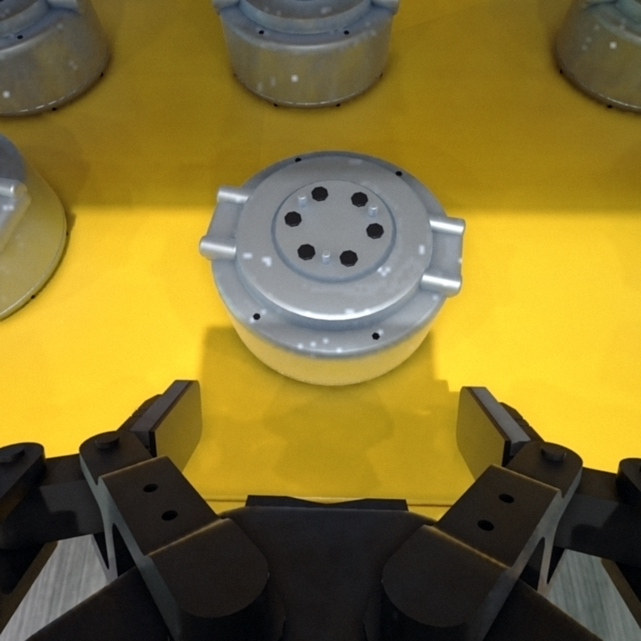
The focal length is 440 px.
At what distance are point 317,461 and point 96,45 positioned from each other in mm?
258

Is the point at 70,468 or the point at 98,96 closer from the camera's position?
the point at 70,468

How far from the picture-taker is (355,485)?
0.166 m

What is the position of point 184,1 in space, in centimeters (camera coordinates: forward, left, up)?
(28.9, 9.0, 21.0)

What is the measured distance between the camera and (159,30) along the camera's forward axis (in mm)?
277

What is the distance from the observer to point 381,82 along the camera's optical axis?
0.839 feet

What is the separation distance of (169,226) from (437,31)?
0.208 m

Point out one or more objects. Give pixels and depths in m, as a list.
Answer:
- grey metal cylinder (359, 245): 0.155 m

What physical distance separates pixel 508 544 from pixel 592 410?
13.9 cm

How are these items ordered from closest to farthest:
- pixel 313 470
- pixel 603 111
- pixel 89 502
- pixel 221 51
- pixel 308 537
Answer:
pixel 308 537
pixel 89 502
pixel 313 470
pixel 603 111
pixel 221 51

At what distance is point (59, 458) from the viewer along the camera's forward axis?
103 millimetres

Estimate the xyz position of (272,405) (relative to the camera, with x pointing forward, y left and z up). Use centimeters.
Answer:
(17.9, 2.0, -3.5)

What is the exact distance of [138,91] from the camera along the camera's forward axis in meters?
0.255

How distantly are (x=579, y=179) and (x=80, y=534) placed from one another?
25.6cm

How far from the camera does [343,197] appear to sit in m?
0.163

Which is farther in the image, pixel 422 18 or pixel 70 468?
pixel 422 18

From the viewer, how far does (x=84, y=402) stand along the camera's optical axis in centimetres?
18.0

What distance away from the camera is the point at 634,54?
218 millimetres
